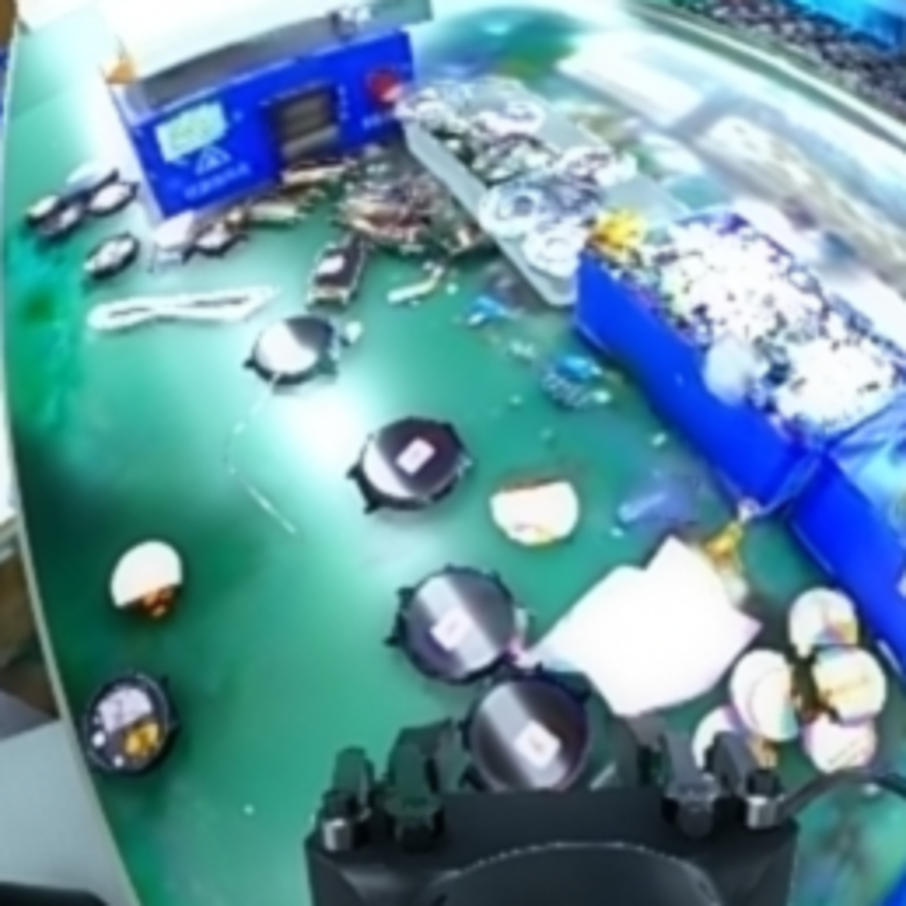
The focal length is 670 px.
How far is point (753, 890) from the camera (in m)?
0.097
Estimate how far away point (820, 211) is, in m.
0.394
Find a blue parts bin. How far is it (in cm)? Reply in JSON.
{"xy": [704, 386], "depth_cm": 26.4}
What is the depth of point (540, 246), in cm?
30.9
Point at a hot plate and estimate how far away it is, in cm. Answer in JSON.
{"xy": [239, 103], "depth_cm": 35.5}
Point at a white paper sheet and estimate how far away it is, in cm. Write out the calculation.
Position in the image: (683, 627)
Edges: (593, 591), (689, 699)
Size in the image = √((689 − 593)² + (699 − 591)²) = 144 px
Real size ≈ 5.6 cm
Depth = focal length × real size ÷ size in the image = 670 × 5.6 ÷ 144 = 26.1 cm
